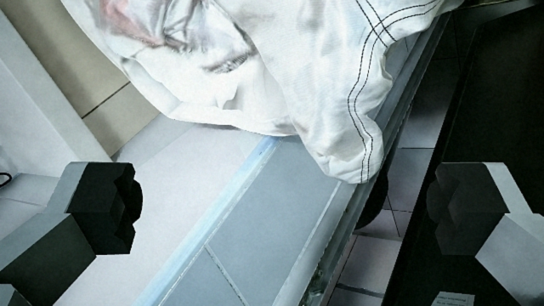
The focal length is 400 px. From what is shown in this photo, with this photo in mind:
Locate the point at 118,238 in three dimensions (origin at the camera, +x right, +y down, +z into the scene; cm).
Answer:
(-3.6, 2.0, 9.5)

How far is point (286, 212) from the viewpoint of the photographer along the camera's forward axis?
452mm

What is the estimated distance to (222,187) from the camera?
1.297ft

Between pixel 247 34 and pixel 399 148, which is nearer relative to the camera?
pixel 247 34

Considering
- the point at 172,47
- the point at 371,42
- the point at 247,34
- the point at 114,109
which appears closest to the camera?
the point at 371,42

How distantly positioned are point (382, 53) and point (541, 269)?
203 millimetres

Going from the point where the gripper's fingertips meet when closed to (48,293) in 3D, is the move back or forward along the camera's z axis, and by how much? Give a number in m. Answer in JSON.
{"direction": "back", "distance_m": 0.017}

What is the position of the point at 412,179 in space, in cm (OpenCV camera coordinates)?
(47.9, 9.1, 137.8)

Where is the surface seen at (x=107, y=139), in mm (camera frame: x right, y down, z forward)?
(-224, -18, 551)

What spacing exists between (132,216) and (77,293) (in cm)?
29.3

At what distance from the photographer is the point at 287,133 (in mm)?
374

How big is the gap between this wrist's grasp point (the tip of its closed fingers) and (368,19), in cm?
19.0

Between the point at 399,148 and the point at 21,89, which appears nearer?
the point at 21,89

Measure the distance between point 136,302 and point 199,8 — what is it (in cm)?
29.7

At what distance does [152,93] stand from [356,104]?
0.262 meters

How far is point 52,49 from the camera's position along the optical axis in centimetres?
49.0

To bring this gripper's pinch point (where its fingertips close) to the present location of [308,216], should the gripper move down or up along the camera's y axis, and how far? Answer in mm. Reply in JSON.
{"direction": "down", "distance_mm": 71}

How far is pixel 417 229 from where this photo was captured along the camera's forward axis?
538 mm

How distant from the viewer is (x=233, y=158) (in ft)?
1.416

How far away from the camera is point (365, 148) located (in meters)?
0.339

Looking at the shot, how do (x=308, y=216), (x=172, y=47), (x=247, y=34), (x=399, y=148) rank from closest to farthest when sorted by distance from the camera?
(x=247, y=34) → (x=172, y=47) → (x=308, y=216) → (x=399, y=148)

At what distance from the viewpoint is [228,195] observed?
1.242 ft

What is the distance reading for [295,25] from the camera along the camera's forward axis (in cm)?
32.4

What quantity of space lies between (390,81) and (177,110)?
268 millimetres

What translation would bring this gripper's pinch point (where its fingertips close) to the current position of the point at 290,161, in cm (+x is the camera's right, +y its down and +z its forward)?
(1.7, 0.4, 34.9)

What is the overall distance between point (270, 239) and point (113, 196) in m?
0.348

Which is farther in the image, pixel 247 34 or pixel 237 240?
pixel 247 34
